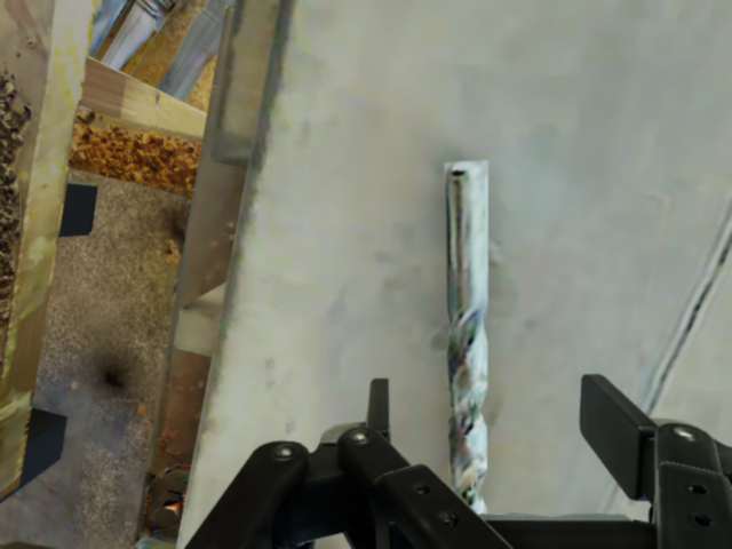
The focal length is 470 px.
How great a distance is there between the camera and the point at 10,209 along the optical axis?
1.073ft

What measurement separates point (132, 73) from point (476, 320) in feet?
3.506

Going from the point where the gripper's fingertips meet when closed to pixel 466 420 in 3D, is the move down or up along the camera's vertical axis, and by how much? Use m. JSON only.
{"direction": "down", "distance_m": 0.022}

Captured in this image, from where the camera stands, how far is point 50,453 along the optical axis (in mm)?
1134

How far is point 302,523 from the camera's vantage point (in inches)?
4.33

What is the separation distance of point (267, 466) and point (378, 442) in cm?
2.6

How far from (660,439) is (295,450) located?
86 mm

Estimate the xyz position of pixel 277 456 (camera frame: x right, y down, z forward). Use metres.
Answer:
(-0.021, 0.043, 0.110)

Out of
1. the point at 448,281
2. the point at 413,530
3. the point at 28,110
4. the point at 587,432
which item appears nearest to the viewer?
the point at 413,530

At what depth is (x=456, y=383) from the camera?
0.207 m

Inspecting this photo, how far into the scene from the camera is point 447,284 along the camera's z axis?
20.3cm

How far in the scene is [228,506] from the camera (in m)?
0.093

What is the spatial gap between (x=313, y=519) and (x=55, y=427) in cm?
129.0

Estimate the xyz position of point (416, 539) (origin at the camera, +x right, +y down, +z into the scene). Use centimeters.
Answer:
(0.9, 4.5, 8.0)

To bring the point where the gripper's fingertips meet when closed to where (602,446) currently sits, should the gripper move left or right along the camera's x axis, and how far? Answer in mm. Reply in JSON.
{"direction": "right", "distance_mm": 31}

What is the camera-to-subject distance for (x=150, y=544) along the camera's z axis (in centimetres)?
34.0

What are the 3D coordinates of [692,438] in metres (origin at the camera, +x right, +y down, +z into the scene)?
(0.076, 0.038, 0.109)

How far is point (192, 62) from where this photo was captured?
96.1 cm

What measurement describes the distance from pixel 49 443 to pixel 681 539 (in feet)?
4.485

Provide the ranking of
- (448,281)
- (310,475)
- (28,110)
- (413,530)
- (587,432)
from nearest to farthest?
(413,530) → (310,475) → (587,432) → (448,281) → (28,110)

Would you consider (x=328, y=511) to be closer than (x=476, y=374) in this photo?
Yes

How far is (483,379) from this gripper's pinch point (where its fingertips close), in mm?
44

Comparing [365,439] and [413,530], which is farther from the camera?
[365,439]

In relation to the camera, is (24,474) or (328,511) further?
(24,474)

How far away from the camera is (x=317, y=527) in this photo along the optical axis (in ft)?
0.365

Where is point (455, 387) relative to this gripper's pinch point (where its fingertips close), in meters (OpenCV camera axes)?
(-0.001, 0.007, 0.042)

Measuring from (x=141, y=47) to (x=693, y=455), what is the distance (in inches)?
44.99
